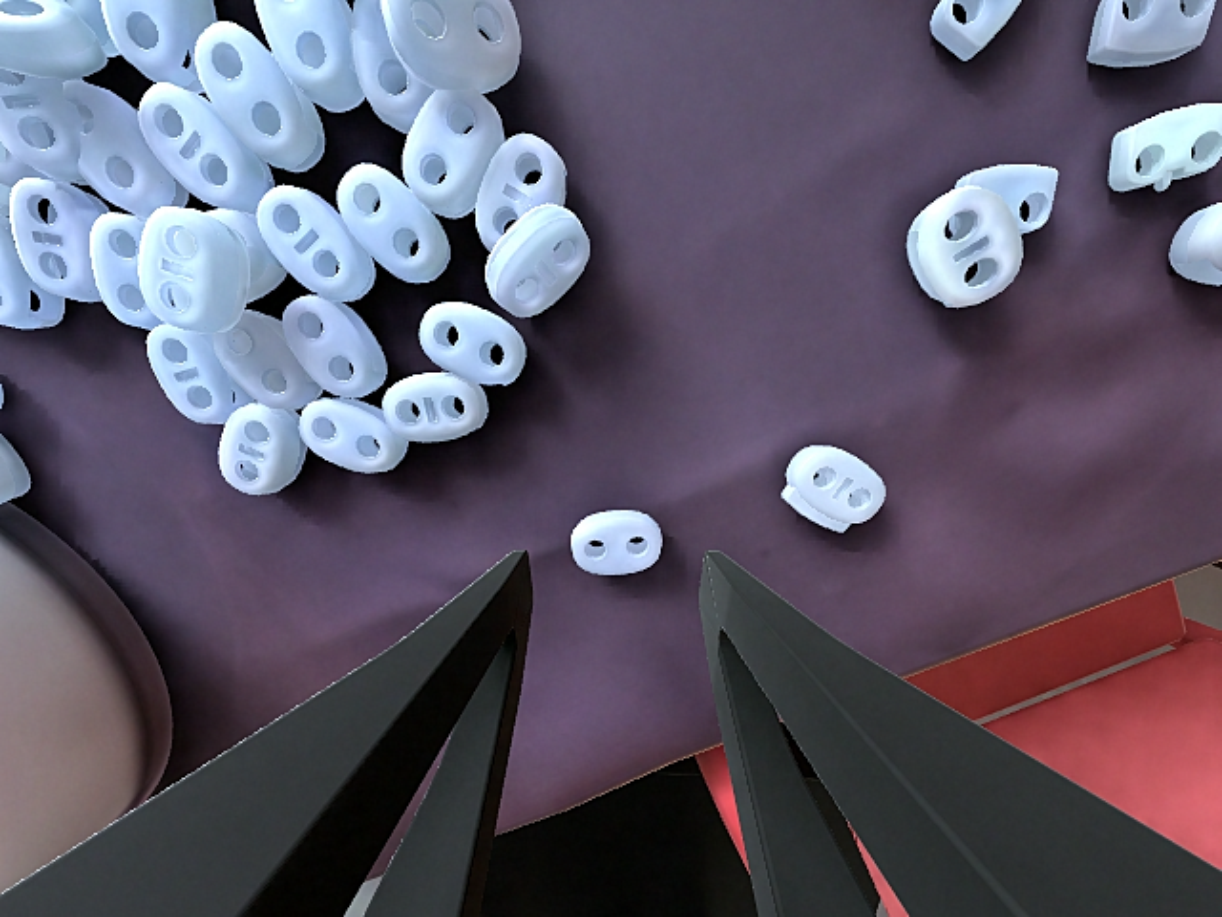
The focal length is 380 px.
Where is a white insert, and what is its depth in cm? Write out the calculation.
Pixel: (1159, 134)
Opposite edges: (1153, 116), (1180, 177)
Apparent size = sqrt((1180 - 1153)^2 + (177 - 116)^2) = 67 px
Physical size: about 1.4 cm
Distance from the camera = focal length * physical size / apparent size = 380 * 1.4 / 67 = 7.9 cm
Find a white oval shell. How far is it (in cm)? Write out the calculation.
Pixel: (594, 560)
Opposite edges: (571, 542), (662, 542)
Apparent size = 662 - 571 = 91 px
Physical size: about 2.2 cm
Distance from the camera = focal length * physical size / apparent size = 380 * 2.2 / 91 = 9.2 cm
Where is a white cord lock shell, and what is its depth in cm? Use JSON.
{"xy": [325, 342], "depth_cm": 8.1}
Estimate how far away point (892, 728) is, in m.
0.03
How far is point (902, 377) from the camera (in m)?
0.09
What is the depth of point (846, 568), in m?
0.10
